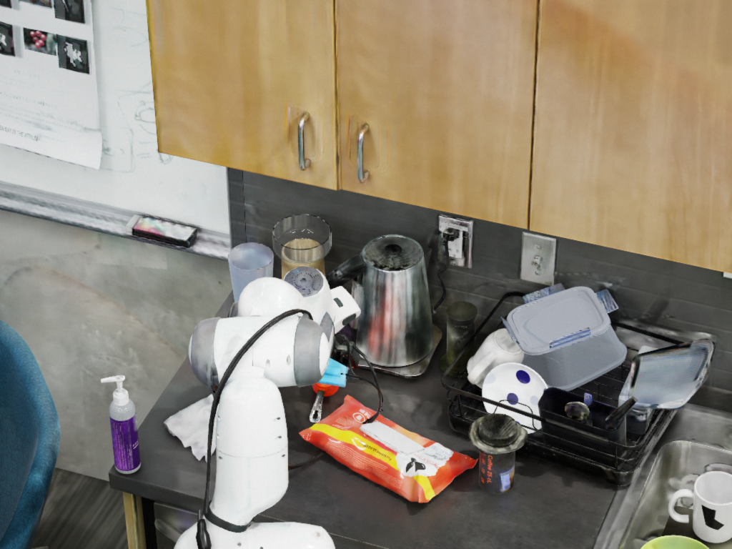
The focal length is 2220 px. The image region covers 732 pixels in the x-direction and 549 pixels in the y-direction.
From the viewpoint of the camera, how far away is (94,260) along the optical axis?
15.856ft

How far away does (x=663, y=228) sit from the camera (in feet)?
11.96

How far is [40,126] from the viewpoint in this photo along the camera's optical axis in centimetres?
459.5

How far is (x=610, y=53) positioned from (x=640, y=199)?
27.4 cm

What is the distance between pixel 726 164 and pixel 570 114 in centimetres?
26.2

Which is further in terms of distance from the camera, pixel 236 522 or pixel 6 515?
pixel 6 515

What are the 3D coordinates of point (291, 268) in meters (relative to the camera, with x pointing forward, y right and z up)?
(4.247, -0.143, 0.012)

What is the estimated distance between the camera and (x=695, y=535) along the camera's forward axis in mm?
4069

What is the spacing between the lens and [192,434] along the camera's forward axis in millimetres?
4099

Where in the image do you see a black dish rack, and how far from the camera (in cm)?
(472, 400), 411.1 cm

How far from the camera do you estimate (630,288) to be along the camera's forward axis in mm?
4126

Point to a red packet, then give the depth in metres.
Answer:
(387, 465), 3.965 metres

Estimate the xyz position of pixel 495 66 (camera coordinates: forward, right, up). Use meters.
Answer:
(3.573, 0.208, 0.335)

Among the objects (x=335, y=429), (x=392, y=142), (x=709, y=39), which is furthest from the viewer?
(x=335, y=429)

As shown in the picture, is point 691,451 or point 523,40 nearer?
point 523,40

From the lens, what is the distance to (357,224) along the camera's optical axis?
14.023 feet

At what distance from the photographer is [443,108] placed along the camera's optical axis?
12.011 feet

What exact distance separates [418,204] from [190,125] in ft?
1.40

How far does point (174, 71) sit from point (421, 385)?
0.81 metres
